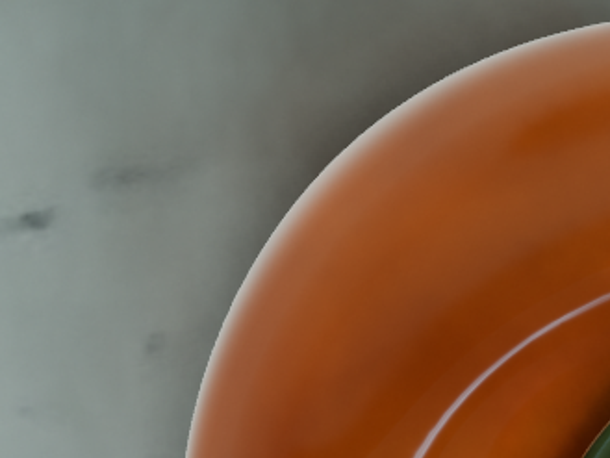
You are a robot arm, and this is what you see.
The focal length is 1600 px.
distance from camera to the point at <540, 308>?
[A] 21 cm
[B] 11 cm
B
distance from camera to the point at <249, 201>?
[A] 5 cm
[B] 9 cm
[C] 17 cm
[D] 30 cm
C
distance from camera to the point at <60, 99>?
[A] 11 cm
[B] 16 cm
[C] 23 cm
B
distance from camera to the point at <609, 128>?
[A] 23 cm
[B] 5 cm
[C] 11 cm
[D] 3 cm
C
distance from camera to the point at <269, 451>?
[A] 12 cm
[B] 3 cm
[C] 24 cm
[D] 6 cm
A
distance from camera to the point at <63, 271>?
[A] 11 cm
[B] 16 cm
B
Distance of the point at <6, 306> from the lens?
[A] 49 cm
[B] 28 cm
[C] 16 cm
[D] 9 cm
C
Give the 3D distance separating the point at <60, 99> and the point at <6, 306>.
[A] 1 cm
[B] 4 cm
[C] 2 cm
C
